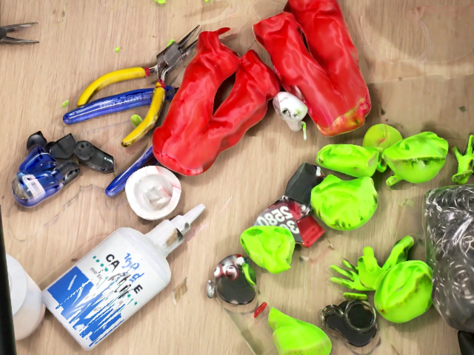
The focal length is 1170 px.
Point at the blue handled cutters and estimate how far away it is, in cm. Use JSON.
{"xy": [147, 96], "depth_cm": 97.9}
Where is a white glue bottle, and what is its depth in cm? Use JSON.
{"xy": [84, 295], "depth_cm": 90.9}
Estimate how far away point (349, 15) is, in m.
1.021
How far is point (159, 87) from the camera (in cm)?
98.2
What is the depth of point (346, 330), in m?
0.947
